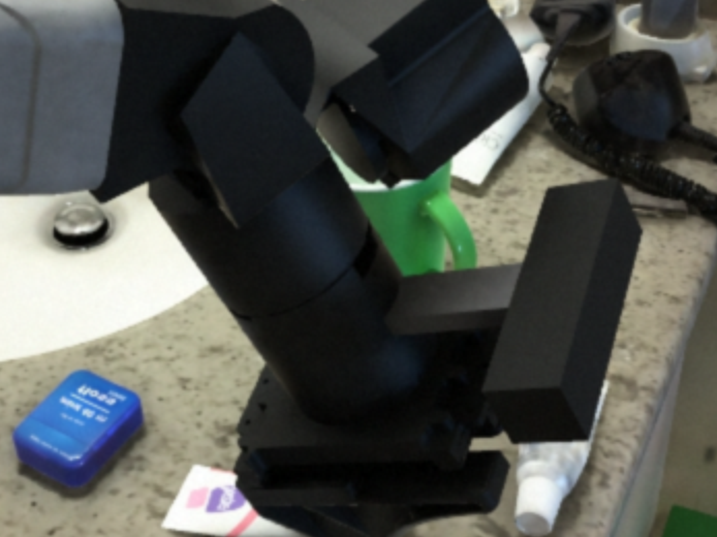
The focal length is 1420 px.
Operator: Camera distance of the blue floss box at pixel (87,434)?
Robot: 627 mm or so.
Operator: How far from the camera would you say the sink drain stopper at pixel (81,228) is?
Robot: 984 mm.
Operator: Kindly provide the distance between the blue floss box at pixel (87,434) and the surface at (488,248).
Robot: 235 mm
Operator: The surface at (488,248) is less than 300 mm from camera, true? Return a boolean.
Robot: False
